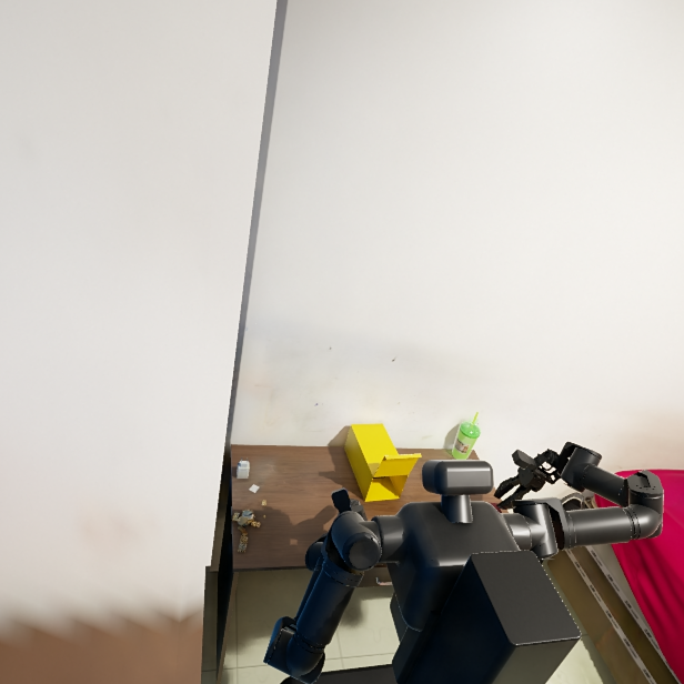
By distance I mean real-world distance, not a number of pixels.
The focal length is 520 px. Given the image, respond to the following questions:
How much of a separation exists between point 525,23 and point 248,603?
231.8cm

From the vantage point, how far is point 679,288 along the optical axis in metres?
1.919

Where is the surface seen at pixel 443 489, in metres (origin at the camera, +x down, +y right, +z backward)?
(0.331, 0.229, -1.163)

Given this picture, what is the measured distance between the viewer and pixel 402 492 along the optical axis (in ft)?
6.200

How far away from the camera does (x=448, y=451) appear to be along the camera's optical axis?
2139mm

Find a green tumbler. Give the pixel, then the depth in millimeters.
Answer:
[472,431], 2022 millimeters

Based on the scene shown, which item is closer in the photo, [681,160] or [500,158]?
[500,158]

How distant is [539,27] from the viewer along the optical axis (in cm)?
135.8

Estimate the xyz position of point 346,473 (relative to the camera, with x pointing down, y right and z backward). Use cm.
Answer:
(48.7, 1.9, -191.5)

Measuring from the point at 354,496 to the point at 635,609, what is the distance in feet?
4.341

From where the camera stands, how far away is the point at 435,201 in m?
1.568

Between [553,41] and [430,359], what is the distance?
3.411 ft

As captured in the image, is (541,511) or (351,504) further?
(351,504)

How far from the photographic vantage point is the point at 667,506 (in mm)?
2239

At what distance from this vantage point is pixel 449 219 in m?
1.607

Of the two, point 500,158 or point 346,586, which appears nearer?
point 346,586

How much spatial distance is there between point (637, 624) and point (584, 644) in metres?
0.366

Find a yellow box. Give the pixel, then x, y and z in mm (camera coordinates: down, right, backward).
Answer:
[370, 449], at (387, 102, -1868)

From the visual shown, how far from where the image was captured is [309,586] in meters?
1.312
